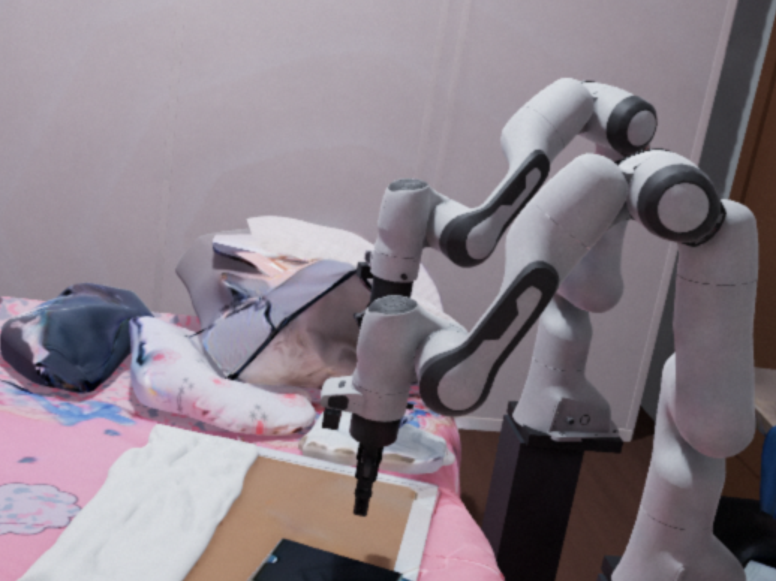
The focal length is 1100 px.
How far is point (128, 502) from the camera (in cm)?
181.3
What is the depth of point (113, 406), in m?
2.21
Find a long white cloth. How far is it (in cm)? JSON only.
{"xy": [122, 542], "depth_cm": 169.9}
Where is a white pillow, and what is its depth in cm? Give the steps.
Pixel: (192, 387)
Edges: (131, 355), (315, 416)
Apparent size = sqrt((315 - 131)^2 + (416 - 355)^2) = 194 px
True size: about 39.6 cm
Depth = focal length * true size / apparent size = 1100 * 39.6 / 194 = 224.5 cm
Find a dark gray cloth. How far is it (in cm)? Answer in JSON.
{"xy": [62, 330], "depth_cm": 225.2}
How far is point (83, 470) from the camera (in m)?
1.92
